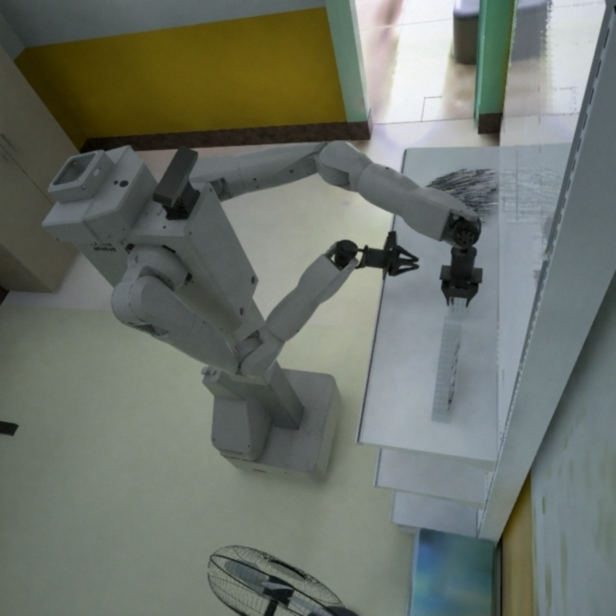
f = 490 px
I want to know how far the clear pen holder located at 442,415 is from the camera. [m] approximately 1.28m
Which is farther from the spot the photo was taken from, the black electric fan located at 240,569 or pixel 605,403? the black electric fan located at 240,569
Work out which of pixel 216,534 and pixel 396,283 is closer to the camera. pixel 396,283
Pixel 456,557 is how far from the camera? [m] approximately 1.90m
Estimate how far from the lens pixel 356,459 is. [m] approximately 2.46m
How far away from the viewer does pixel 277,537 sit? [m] approximately 2.34m
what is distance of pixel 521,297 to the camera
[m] approximately 0.85m
